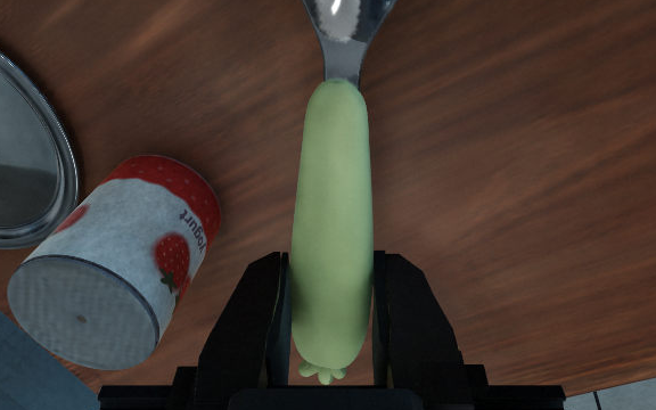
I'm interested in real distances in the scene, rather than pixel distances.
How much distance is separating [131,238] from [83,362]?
4.5 centimetres

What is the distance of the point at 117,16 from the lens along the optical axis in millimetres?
168

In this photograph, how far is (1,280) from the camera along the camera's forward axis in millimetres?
247

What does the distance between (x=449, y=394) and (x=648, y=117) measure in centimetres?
11.0

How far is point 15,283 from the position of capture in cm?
15.3

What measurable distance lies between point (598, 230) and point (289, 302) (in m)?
0.11

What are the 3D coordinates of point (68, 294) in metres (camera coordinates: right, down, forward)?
(-0.072, 0.025, 0.152)

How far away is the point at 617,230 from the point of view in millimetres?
182

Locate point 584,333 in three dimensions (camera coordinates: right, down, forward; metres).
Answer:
(0.101, 0.050, 0.209)

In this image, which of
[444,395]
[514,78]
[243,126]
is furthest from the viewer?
[243,126]

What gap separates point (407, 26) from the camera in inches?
6.13

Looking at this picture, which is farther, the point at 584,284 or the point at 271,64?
the point at 584,284

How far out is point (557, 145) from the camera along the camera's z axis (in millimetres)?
168

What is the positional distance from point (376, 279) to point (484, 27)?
0.08 meters

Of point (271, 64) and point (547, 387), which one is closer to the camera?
point (547, 387)

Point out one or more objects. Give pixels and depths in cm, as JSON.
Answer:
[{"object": "green handled spoon", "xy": [345, 277], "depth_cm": 13.7}]

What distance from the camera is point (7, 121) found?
7.64 inches

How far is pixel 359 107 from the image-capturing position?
0.375 ft
